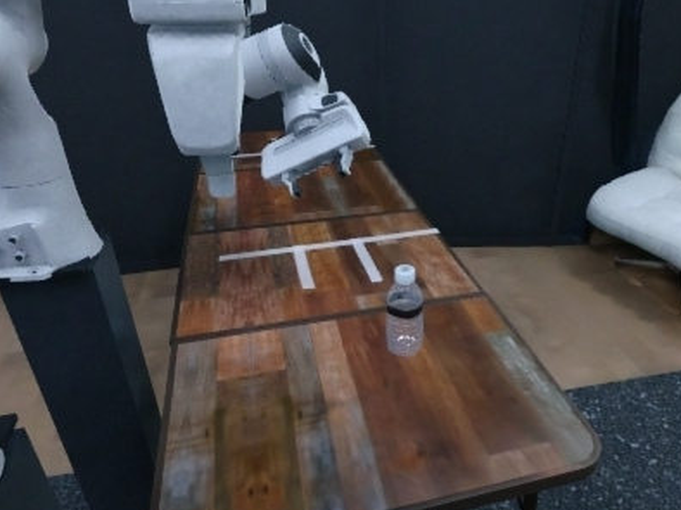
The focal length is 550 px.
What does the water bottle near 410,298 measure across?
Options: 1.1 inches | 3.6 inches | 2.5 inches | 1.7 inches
2.5 inches
